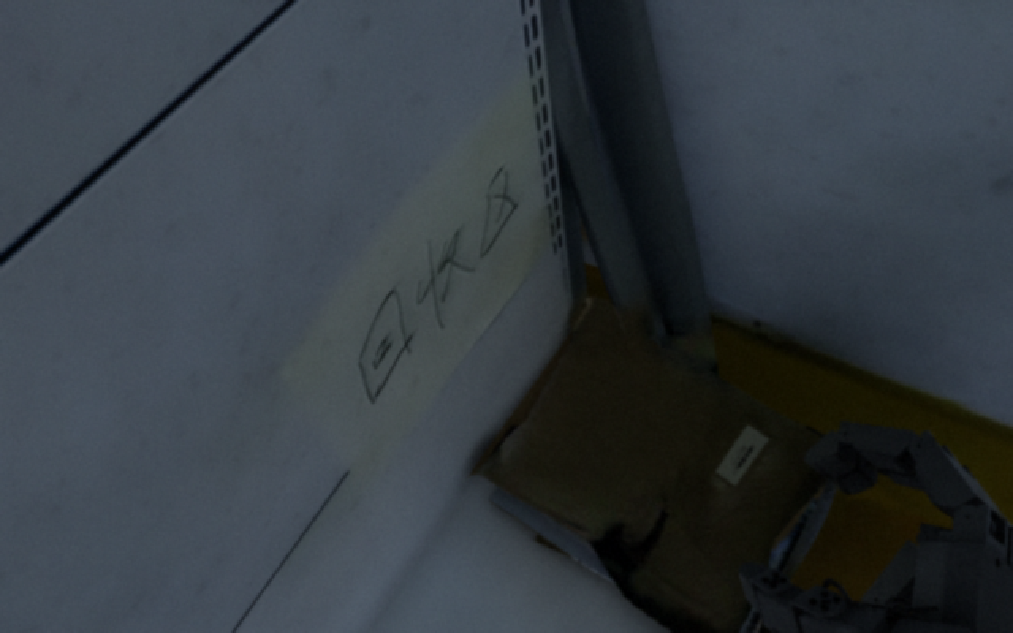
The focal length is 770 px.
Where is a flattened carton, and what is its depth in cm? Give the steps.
Position in the image: (532, 515)
Endpoints: (494, 492), (606, 569)
Apparent size = sqrt((606 - 494)**2 + (569 - 492)**2) = 136 px
Actual size ~ 12.5 cm
Distance from the camera = focal length * actual size / apparent size = 770 * 12.5 / 136 = 70.8 cm
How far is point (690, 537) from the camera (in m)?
0.668
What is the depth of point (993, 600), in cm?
40.5
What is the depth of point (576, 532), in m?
0.676
